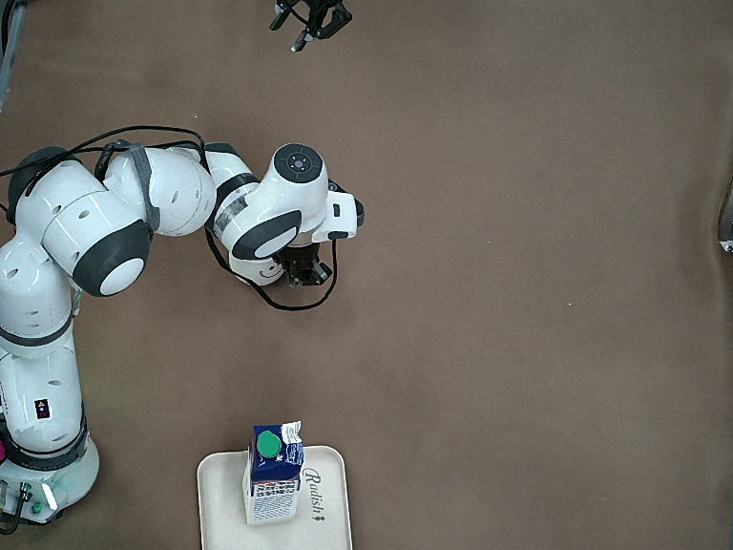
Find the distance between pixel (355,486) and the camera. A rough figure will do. about 444 centimetres
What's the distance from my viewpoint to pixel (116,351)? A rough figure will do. about 453 centimetres
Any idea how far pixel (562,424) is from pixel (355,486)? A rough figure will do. about 33 centimetres
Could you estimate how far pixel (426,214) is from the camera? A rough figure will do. about 466 centimetres
